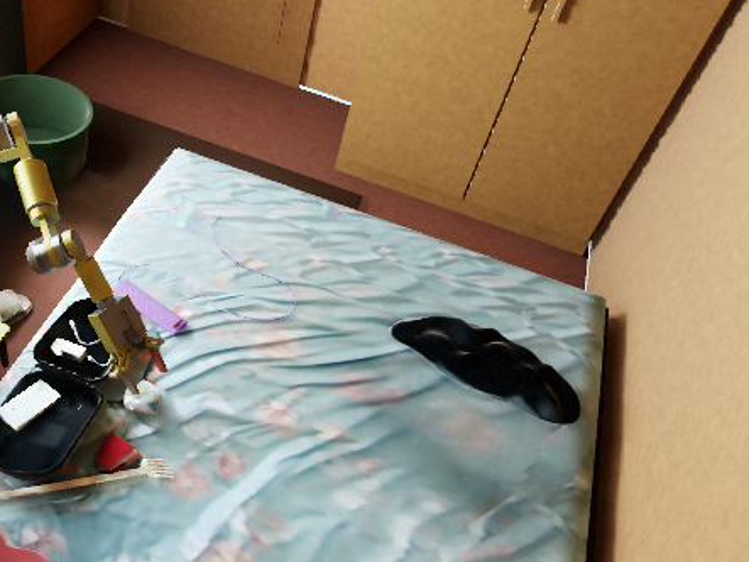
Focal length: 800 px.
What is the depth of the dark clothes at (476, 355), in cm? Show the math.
Physical size ≈ 50.4 cm
Endpoints: (400, 321), (579, 402)
Apparent size = √((579 - 400)² + (402 - 321)²) = 196 px
Distance from the camera = focal length × physical size / apparent size = 800 × 50.4 / 196 = 205.7 cm
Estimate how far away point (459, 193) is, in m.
3.084
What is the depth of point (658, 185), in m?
2.580
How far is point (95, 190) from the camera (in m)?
2.828
